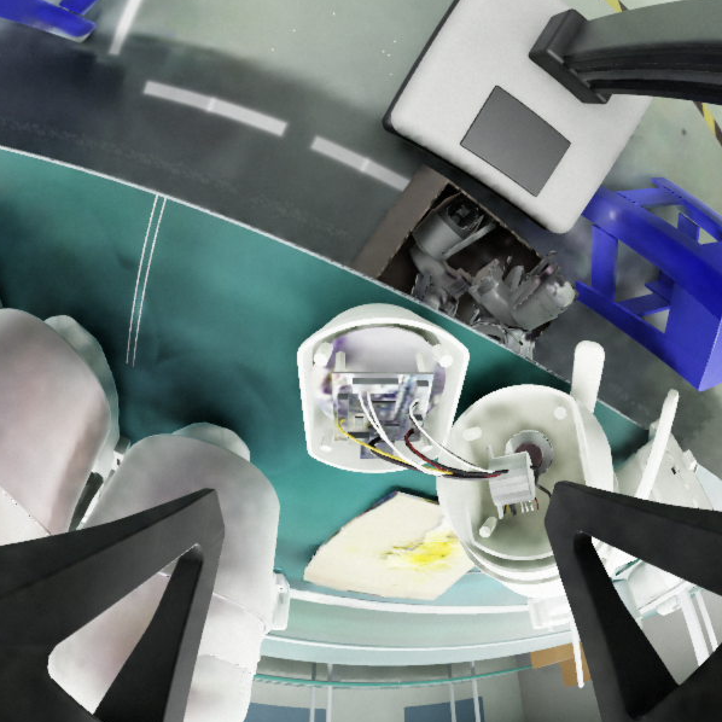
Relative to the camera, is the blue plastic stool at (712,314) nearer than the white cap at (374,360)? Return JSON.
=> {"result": false}
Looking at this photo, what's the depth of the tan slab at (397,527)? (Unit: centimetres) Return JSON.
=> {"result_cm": 28.1}
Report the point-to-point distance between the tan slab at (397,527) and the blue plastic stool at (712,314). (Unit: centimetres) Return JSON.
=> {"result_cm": 69.8}
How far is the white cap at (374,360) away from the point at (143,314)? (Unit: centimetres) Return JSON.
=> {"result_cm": 12.1}
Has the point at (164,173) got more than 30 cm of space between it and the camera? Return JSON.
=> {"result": true}
